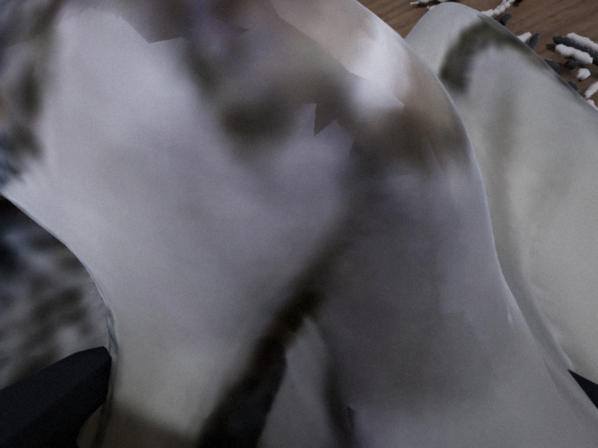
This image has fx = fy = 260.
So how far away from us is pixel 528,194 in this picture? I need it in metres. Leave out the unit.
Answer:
0.089
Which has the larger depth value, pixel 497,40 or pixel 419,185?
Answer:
pixel 497,40
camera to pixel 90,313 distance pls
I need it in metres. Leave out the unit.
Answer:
0.067
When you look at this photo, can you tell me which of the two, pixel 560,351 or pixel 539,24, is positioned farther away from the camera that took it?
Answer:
pixel 539,24
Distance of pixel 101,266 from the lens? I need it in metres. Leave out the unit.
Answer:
0.050
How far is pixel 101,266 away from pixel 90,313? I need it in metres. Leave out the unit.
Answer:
0.027
